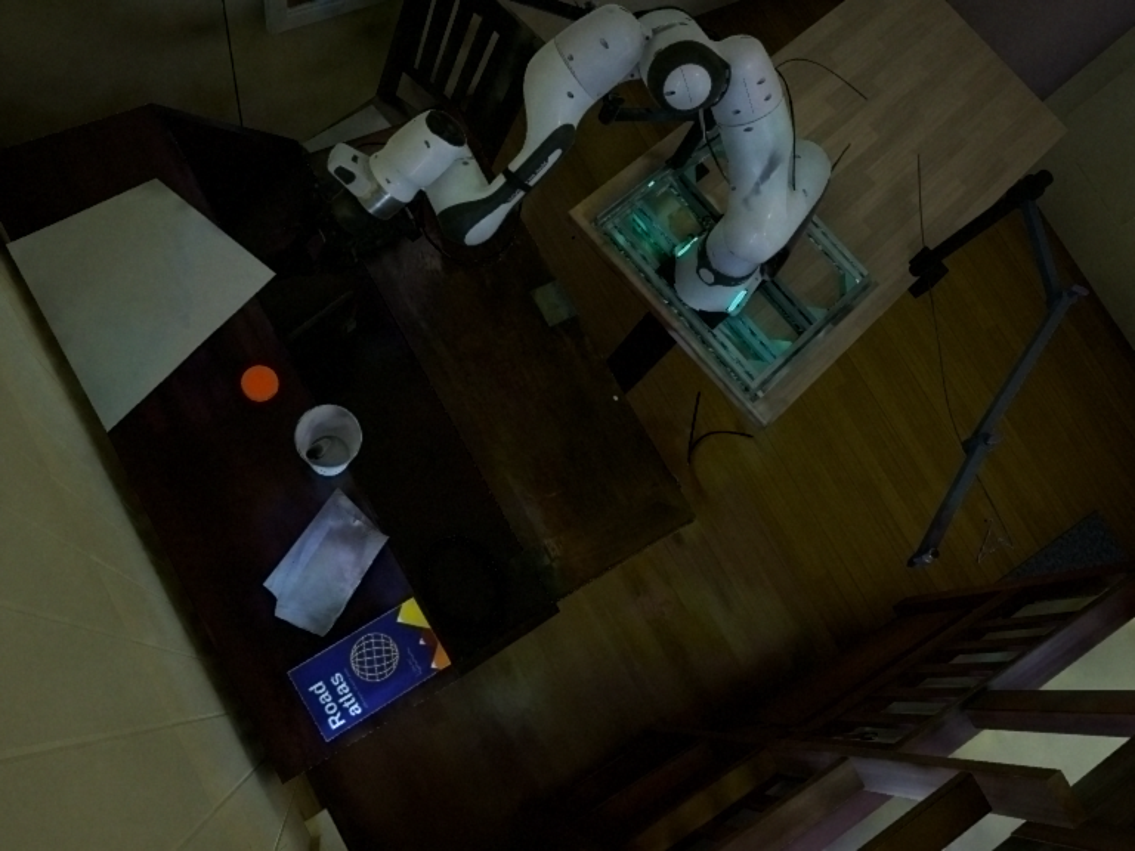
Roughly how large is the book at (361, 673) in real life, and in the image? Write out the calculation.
True span ≈ 18.9 cm
Edge pixels: (307, 706), (432, 631)
Span in pixels = √((432 - 307)² + (706 - 631)²) = 146 px
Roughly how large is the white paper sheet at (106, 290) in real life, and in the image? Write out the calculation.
True span ≈ 27.6 cm
Edge pixels: (56, 338), (194, 209)
Span in pixels = √((194 - 56)² + (338 - 209)²) = 189 px
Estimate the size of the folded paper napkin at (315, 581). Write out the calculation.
True span ≈ 18.0 cm
Edge pixels: (286, 620), (366, 515)
Span in pixels = √((366 - 286)² + (620 - 515)²) = 132 px
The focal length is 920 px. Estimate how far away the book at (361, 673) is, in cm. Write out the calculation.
Distance from the camera = focal length · true span / span in pixels = 920 · 18.9 / 146 = 119.1 cm
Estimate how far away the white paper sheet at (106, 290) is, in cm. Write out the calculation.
Distance from the camera = focal length · true span / span in pixels = 920 · 27.6 / 189 = 134.3 cm
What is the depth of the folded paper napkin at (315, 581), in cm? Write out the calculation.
Distance from the camera = focal length · true span / span in pixels = 920 · 18.0 / 132 = 125.5 cm
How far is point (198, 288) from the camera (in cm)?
136.4
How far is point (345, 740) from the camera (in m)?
1.24
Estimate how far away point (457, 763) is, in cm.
227.4
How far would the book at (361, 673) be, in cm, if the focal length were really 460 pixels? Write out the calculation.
Distance from the camera = focal length · true span / span in pixels = 460 · 18.9 / 146 = 59.5 cm
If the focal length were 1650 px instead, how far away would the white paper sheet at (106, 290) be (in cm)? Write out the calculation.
Distance from the camera = focal length · true span / span in pixels = 1650 · 27.6 / 189 = 241.0 cm
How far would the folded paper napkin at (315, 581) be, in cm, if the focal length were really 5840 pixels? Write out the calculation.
Distance from the camera = focal length · true span / span in pixels = 5840 · 18.0 / 132 = 796.4 cm
